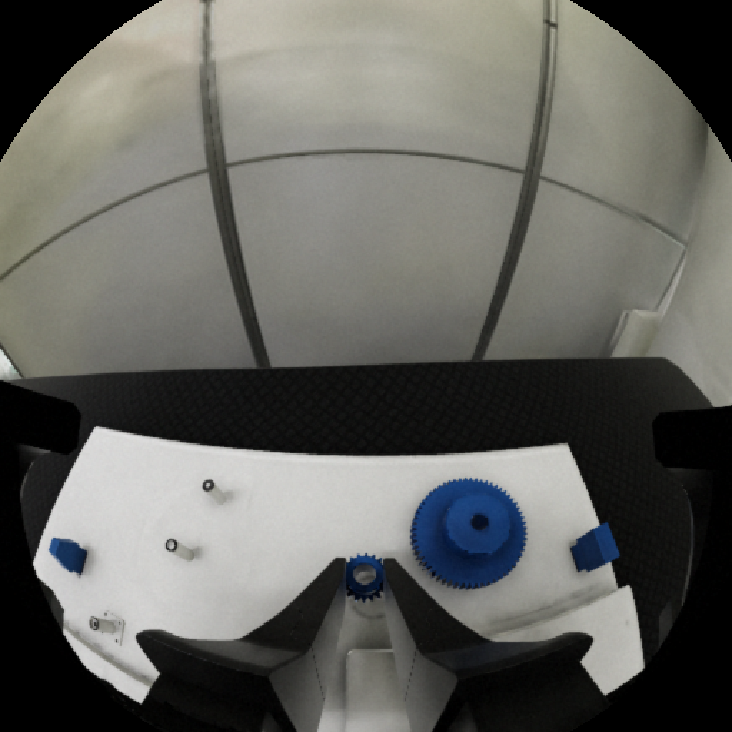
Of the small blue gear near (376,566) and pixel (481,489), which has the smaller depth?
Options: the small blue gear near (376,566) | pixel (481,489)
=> the small blue gear near (376,566)
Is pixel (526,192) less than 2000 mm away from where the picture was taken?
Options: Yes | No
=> Yes
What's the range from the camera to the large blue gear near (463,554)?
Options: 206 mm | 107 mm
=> 107 mm
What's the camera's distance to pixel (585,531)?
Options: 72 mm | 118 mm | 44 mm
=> 118 mm
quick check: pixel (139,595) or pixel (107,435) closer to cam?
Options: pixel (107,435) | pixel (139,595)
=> pixel (139,595)
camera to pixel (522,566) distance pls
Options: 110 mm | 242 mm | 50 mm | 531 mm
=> 110 mm
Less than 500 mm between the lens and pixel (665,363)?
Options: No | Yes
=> Yes
